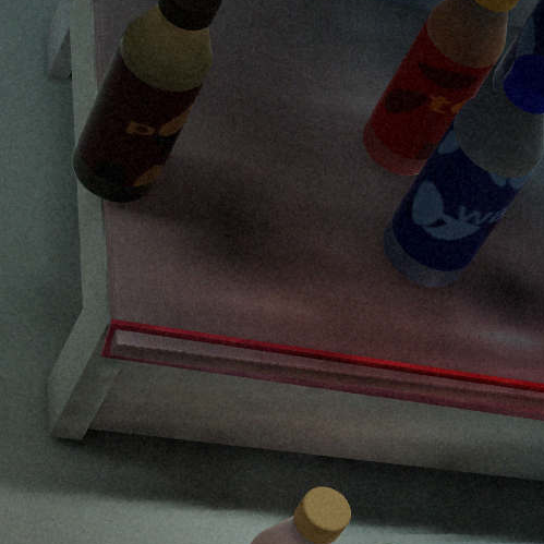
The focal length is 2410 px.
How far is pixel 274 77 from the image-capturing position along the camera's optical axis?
1.881 metres

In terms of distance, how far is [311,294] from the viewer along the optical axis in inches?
69.42

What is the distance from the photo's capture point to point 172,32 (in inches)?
64.02

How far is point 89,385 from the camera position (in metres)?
1.758

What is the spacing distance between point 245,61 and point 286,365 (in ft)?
0.934

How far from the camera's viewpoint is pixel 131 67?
1.647 metres

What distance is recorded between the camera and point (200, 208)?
1775mm

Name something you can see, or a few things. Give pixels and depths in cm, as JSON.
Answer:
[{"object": "drink", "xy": [467, 177], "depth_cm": 170.9}]

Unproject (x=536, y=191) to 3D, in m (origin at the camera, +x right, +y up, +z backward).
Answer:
(0.211, 0.064, -1.909)

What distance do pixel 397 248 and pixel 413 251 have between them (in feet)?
0.056

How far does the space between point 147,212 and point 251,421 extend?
0.615 ft

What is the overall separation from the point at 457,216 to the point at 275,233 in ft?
0.461

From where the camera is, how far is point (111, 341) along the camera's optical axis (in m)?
1.688

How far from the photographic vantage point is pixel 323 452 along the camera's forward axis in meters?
1.873

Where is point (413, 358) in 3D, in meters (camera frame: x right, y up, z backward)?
(0.104, -0.063, -1.762)
